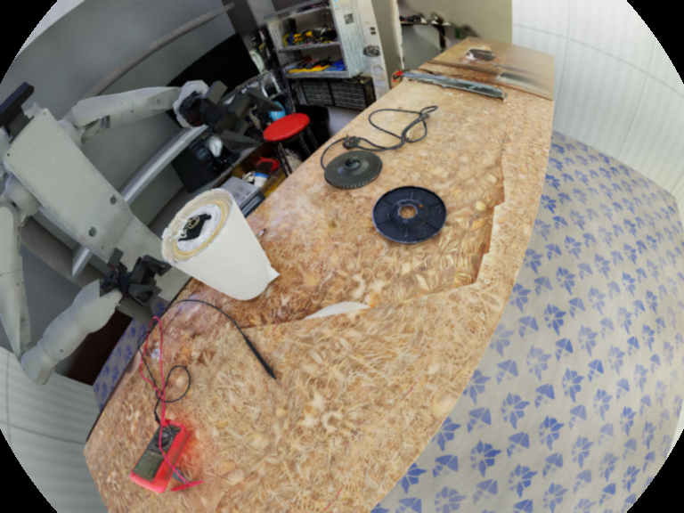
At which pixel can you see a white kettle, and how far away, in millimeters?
(227, 242), 390 millimeters

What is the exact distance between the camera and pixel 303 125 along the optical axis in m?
1.476

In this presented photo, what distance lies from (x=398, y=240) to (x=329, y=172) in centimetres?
29.0

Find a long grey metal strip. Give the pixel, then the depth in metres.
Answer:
(474, 90), 0.772 metres

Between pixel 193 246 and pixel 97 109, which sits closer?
pixel 193 246

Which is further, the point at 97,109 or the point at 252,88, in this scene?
the point at 97,109

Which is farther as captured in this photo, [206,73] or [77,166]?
[206,73]

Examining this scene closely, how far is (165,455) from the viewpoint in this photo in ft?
1.021

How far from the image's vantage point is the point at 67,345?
15.79 inches

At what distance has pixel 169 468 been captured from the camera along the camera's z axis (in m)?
0.302

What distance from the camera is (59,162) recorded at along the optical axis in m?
0.384

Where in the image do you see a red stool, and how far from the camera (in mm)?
(274, 135), 1490 mm

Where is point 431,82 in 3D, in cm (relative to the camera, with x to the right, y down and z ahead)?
(36.7, -71.3, 87.5)

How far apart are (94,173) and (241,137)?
0.540 meters

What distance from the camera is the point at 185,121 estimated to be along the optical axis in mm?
477

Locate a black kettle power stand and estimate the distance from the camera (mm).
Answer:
(349, 170), 659 mm

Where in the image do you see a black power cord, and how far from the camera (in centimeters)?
(347, 142), 74.2 centimeters

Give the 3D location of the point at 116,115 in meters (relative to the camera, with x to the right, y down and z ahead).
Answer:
(-0.742, -0.464, 0.551)

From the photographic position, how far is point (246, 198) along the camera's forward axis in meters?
1.522

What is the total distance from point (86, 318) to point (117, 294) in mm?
122

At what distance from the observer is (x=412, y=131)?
0.706m

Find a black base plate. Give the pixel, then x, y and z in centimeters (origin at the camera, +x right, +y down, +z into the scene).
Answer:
(427,222), at (17.7, -7.1, 52.7)

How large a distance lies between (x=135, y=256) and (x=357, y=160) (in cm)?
81.6
